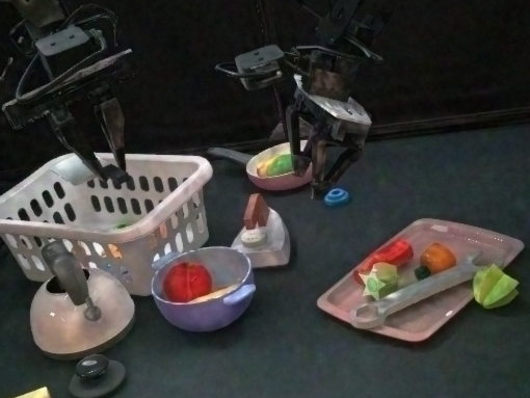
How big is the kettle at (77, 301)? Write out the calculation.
Real span ≈ 11.5 cm
Endpoints: (43, 352), (99, 269)
Apparent span = √((99 - 43)² + (352 - 269)²) = 100 px
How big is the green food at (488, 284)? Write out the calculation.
Real span ≈ 4.6 cm
Endpoints: (475, 275), (510, 301)
Apparent span = √((510 - 475)² + (301 - 275)²) = 44 px
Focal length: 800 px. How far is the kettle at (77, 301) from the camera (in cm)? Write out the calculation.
Depth = focal length · real span / apparent span = 800 · 11.5 / 100 = 92.0 cm
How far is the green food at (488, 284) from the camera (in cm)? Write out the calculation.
Depth = focal length · real span / apparent span = 800 · 4.6 / 44 = 83.6 cm
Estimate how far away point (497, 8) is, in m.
1.140
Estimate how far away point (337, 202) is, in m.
1.100
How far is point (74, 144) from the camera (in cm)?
86.9
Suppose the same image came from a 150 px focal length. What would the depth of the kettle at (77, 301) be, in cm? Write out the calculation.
Depth = focal length · real span / apparent span = 150 · 11.5 / 100 = 17.2 cm
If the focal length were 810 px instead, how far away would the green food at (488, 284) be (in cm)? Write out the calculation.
Depth = focal length · real span / apparent span = 810 · 4.6 / 44 = 84.7 cm
